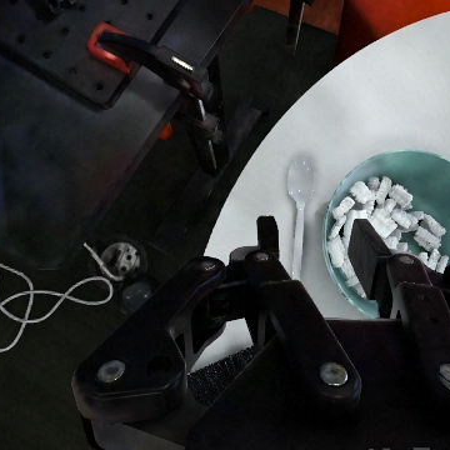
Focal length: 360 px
Q: How far laterally do the gripper fingers have to travel to be aligned with pixel (x=24, y=60), in cm?
A: 22.0cm left
Q: How far laterally do the gripper fingers have to travel to be aligned with pixel (x=124, y=20), in cm?
A: 13.6cm left
Q: Fingertips to the white spoon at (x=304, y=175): how far, in cm?
A: 23.1cm
